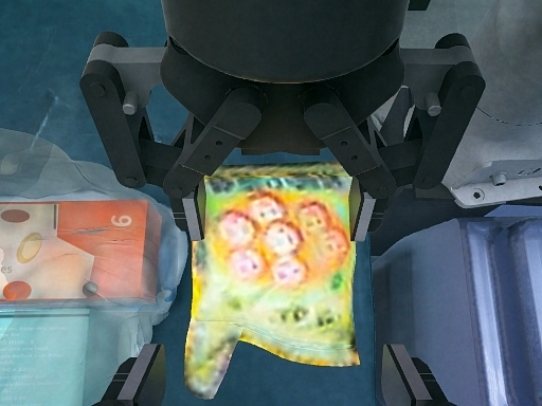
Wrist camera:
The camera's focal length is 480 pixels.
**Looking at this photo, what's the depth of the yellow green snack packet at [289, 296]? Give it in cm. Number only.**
22.5

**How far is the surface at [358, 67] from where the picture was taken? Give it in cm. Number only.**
13.4

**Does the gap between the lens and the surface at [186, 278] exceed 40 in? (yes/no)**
no

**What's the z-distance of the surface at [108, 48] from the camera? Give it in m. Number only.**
0.167

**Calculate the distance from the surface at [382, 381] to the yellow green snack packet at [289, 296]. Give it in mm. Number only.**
57

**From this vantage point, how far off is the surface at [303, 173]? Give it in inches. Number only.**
10.1

